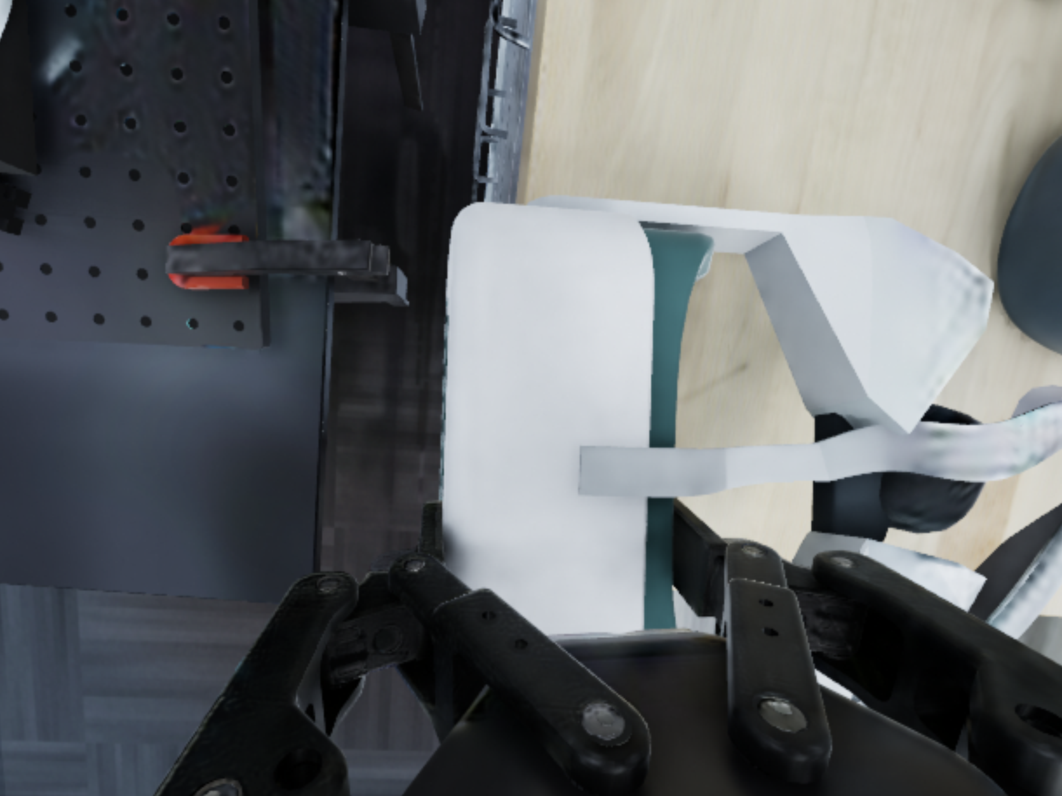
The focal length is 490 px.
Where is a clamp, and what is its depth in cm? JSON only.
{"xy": [364, 269], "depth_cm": 24.5}
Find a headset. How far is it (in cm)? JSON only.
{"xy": [578, 547], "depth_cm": 13.7}
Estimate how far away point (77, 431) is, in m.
0.29
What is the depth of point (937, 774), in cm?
6.5
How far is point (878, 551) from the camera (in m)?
0.17
